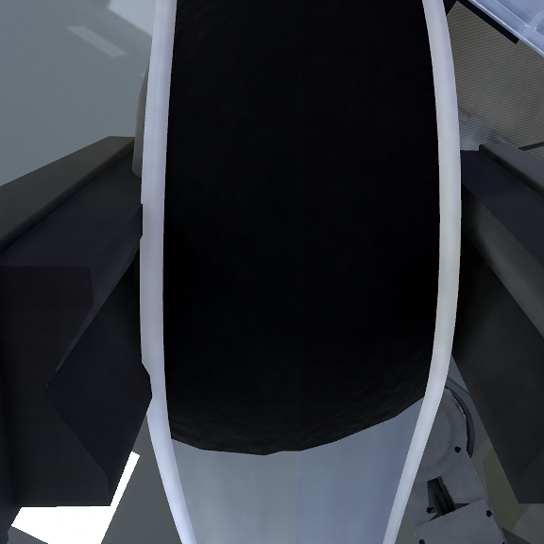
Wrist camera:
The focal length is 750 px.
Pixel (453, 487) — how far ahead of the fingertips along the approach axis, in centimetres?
approximately 27 cm

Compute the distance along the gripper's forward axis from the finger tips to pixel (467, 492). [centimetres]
approximately 26 cm

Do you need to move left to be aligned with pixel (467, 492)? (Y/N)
N

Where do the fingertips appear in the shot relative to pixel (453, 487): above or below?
above

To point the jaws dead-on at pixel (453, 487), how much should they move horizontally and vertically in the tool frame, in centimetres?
right 9 cm and down 24 cm

